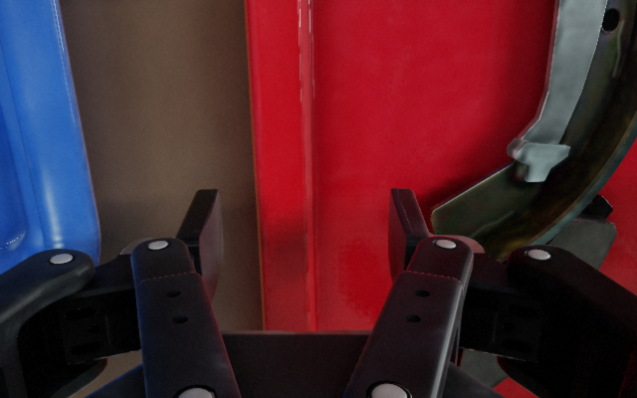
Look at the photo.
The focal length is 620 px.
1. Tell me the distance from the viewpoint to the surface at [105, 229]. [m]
0.209 meters.
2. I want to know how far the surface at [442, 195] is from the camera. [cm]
23.6 centimeters.
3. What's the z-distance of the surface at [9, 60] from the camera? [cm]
15.3 centimeters.
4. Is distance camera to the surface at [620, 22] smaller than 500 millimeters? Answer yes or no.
Yes.
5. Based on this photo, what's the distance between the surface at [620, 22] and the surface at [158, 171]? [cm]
16.5 centimeters.
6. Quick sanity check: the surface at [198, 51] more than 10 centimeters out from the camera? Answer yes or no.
Yes.
